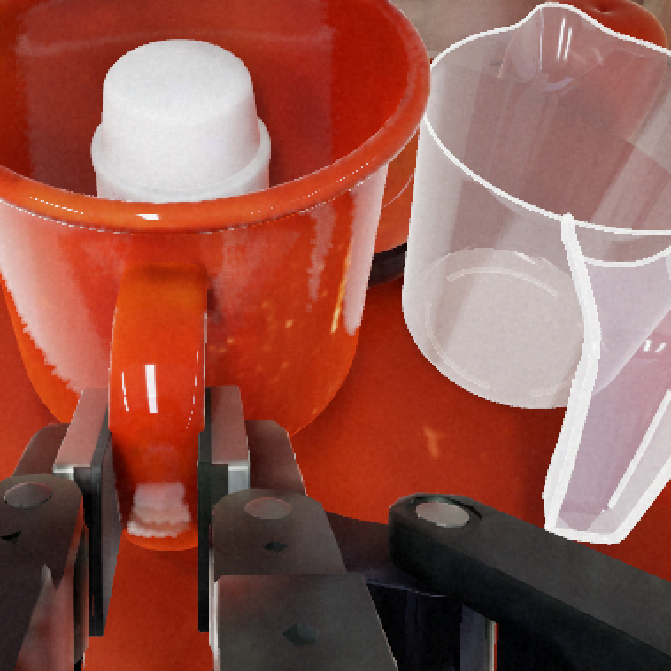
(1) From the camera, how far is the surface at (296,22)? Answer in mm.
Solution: Roughly 167mm
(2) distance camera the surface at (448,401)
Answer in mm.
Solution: Roughly 251mm
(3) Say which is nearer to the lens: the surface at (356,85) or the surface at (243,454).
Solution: The surface at (243,454)
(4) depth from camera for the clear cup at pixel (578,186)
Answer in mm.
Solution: Roughly 260mm
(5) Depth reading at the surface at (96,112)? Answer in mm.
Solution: Roughly 180mm
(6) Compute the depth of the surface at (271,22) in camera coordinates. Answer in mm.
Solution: Roughly 169mm
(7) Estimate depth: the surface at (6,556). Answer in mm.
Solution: Roughly 77mm
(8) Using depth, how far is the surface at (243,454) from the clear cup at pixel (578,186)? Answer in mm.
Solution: Roughly 191mm
